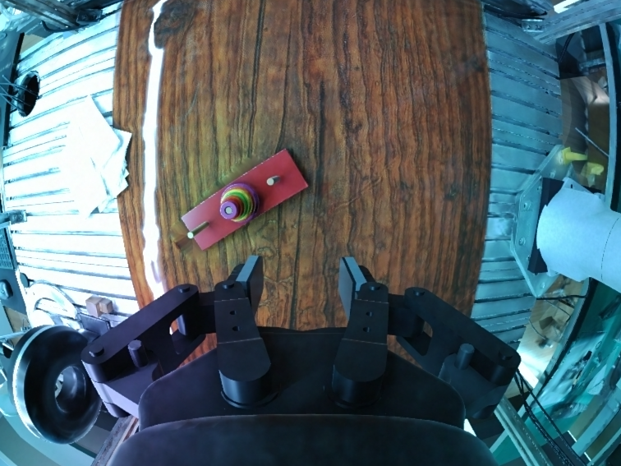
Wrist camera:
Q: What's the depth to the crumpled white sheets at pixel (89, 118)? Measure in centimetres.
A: 31.7 centimetres
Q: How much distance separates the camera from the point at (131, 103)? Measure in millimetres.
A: 330 millimetres
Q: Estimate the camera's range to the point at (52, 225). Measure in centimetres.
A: 37.8 centimetres
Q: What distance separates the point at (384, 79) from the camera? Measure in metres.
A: 0.332 metres
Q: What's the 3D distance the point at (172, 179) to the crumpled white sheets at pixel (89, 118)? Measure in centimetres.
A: 19.3 centimetres
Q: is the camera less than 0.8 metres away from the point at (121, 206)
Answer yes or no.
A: Yes
